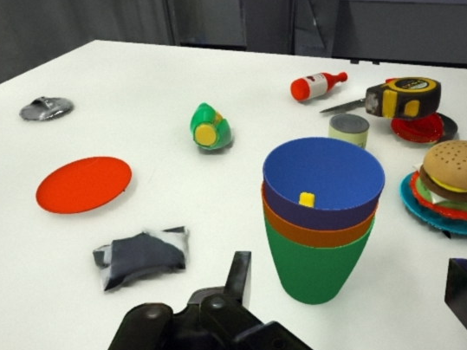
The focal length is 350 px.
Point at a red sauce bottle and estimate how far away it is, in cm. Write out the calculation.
Location: (302, 88)
Opposite edges: (315, 73), (322, 94)
Apparent size = sqrt((322 - 315)^2 + (94 - 73)^2) = 22 px
Real size: about 3.5 cm
Distance = focal length * real size / apparent size = 350 * 3.5 / 22 = 55.7 cm
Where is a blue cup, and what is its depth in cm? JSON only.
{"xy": [341, 180], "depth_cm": 26.4}
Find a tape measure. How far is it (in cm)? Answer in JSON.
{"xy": [422, 102], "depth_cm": 43.1}
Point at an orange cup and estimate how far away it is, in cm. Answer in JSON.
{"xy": [321, 238], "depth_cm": 20.6}
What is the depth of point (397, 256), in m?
0.31
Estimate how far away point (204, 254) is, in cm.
30.9
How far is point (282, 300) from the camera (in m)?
0.27
